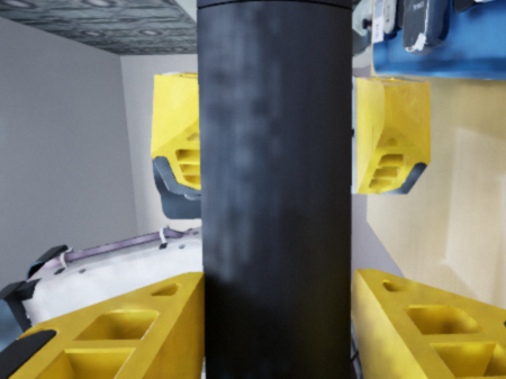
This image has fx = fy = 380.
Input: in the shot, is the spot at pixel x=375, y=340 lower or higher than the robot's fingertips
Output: lower
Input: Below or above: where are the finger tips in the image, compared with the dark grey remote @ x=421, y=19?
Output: below
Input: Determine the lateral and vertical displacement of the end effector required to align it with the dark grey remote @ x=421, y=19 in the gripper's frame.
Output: 12.4 cm to the right, 2.9 cm up
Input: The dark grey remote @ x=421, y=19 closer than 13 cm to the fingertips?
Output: nope
